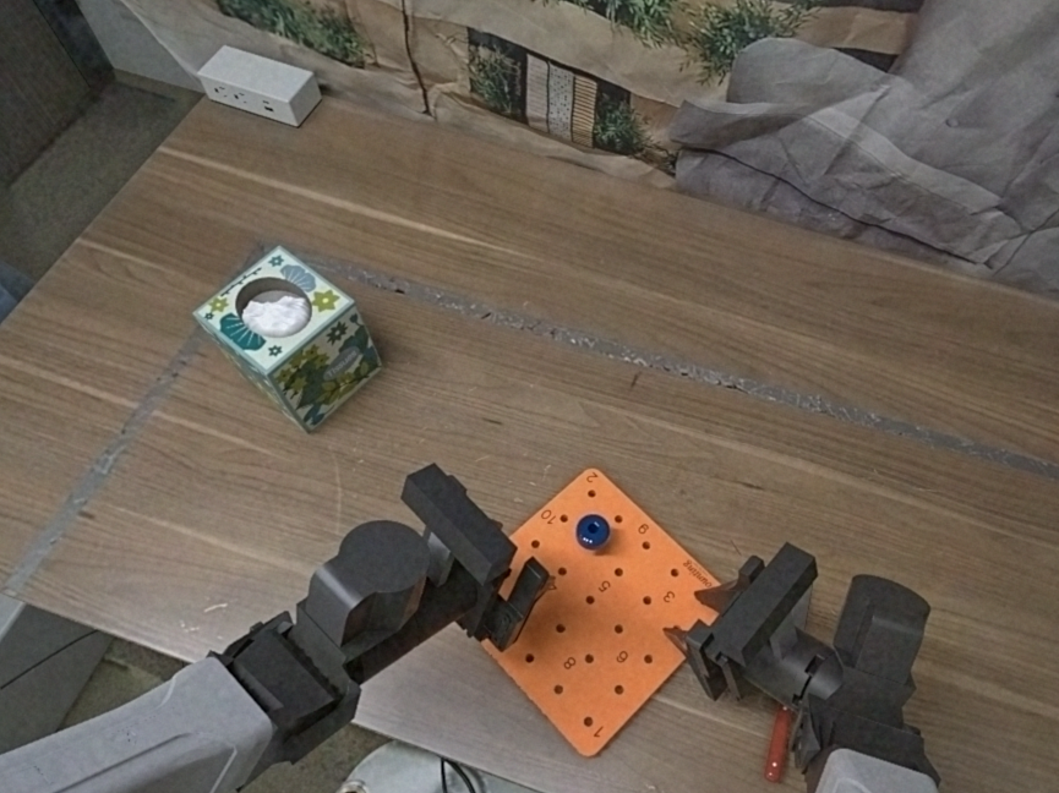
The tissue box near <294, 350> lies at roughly 73.8 centimetres from the camera.
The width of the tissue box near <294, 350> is 16.4 centimetres.
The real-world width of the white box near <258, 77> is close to 7.6 centimetres.
